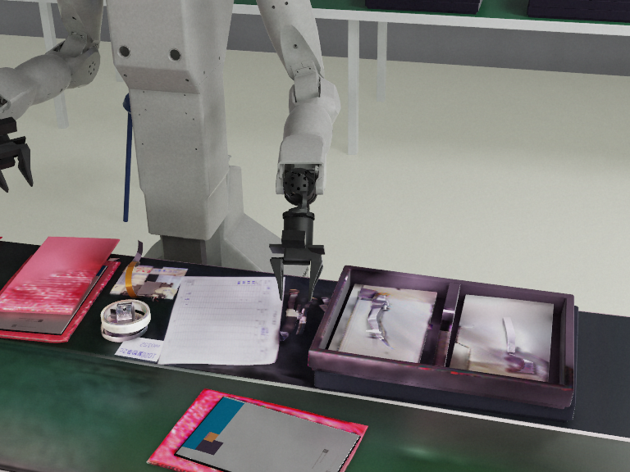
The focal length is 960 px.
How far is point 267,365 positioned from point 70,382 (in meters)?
0.342

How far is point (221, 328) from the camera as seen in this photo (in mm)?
1774

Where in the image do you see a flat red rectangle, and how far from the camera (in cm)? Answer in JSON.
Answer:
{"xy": [75, 320], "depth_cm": 180.2}

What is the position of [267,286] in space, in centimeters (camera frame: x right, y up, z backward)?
(-9.4, -10.1, -190.5)

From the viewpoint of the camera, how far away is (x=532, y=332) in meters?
1.650

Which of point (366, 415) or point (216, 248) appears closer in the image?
point (366, 415)

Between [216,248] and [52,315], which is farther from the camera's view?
[216,248]

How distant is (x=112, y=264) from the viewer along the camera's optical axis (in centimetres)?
198.3

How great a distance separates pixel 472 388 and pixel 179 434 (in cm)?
47.5

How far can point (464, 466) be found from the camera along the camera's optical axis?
146.0 centimetres

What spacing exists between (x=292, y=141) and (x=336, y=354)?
52.6 centimetres

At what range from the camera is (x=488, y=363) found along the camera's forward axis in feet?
5.160

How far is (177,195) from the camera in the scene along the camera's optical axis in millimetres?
2332

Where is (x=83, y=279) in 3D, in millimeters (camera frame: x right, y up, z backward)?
(-465, -86, -1914)

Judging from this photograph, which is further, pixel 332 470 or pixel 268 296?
pixel 268 296

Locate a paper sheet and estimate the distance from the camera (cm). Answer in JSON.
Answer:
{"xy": [196, 317], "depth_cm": 180.8}

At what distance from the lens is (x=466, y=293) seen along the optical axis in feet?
5.797

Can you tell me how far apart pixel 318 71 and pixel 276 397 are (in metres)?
0.884

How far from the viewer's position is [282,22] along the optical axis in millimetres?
2101
